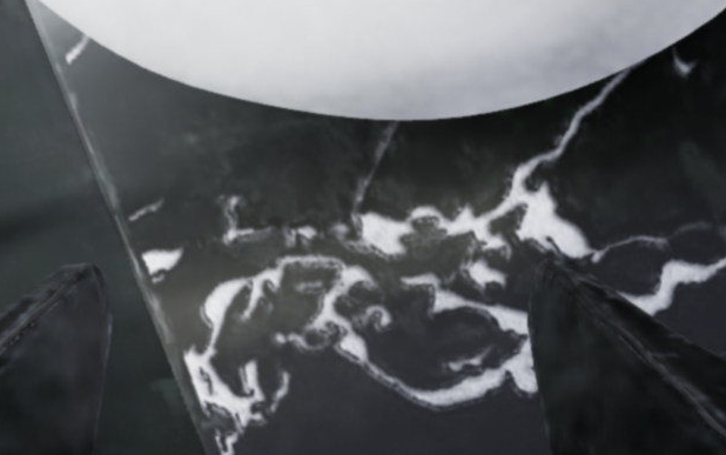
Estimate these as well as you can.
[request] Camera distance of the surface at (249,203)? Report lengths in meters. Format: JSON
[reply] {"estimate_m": 0.220}
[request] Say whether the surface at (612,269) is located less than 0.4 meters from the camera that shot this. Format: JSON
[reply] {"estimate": true}
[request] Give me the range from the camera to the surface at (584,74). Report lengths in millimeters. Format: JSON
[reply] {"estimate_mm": 105}
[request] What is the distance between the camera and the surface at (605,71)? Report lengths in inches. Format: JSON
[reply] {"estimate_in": 4.2}
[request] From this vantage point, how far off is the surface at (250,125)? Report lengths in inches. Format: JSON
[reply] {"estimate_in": 8.4}
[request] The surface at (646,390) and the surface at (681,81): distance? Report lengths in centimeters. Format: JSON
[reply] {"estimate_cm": 12.2}
